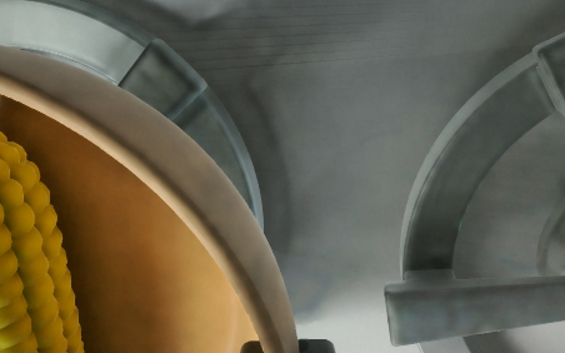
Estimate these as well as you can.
depth from camera for the point at x=115, y=308
0.147 m
What depth does the camera see the point at x=308, y=167 at?
0.192 m
I want to know how far the point at x=299, y=169 is from the camera.
0.193 m
Estimate the camera's range to the point at x=211, y=308.
0.144 m
what depth is the point at x=29, y=29 at
0.177 m
